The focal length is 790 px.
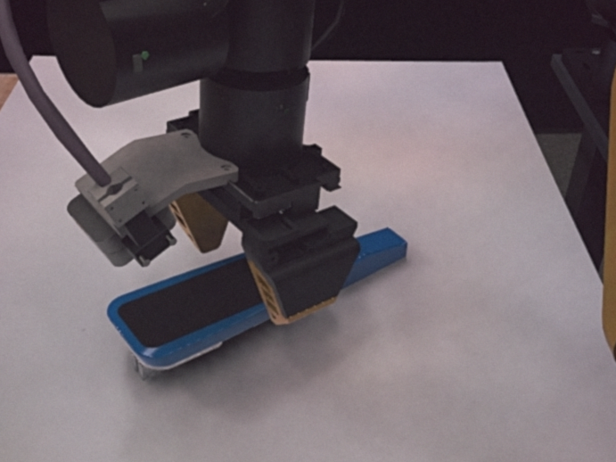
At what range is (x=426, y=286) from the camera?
0.554 meters

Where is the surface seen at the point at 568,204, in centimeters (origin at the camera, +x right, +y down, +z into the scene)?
(28.2, -2.9, 86.0)

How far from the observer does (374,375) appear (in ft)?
1.600

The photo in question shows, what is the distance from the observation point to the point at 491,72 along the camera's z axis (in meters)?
0.812

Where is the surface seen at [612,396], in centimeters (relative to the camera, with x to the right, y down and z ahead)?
(18.4, 10.0, 47.9)

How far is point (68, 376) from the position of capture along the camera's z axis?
0.481 meters

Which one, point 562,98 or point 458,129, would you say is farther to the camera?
point 562,98

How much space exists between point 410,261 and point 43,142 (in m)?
0.343

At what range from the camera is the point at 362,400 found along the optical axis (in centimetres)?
47.2

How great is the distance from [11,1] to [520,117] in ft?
3.975

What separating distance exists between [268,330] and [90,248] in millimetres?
157

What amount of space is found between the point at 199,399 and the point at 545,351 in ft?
0.724

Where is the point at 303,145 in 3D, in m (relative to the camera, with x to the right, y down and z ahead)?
(-0.002, -0.047, 0.441)

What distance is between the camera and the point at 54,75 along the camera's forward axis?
78.7cm

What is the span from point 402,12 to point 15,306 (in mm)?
1409

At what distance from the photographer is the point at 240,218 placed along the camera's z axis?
0.405 metres

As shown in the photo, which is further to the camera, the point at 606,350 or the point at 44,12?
the point at 44,12

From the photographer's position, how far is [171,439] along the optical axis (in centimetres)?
44.6

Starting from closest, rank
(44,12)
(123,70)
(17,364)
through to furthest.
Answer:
(123,70) < (17,364) < (44,12)

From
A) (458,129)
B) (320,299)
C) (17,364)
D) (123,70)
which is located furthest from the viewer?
(458,129)

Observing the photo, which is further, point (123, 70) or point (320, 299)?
point (320, 299)

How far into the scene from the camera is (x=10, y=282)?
54.7cm

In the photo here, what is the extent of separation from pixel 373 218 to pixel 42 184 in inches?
10.61
